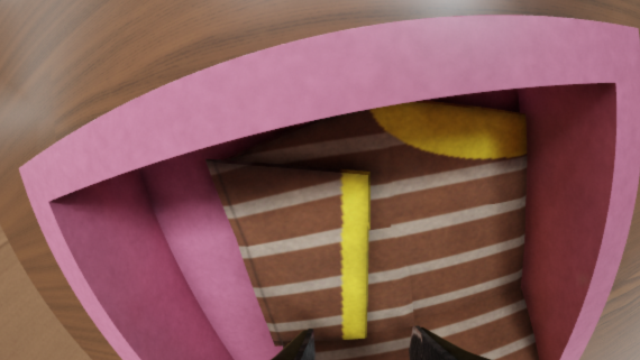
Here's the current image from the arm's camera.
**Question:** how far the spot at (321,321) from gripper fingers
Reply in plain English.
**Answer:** approx 0.060 m

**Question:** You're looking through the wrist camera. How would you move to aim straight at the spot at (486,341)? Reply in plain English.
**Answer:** Shift 0.085 m to the right and 0.044 m down.

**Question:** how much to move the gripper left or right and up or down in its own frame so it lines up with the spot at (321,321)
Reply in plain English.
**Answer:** Aligning the claw with the spot at (321,321) in gripper coordinates takes 0.020 m to the left and 0.026 m down.

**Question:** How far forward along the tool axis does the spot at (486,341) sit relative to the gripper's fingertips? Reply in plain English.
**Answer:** 0.040 m in the pointing direction.

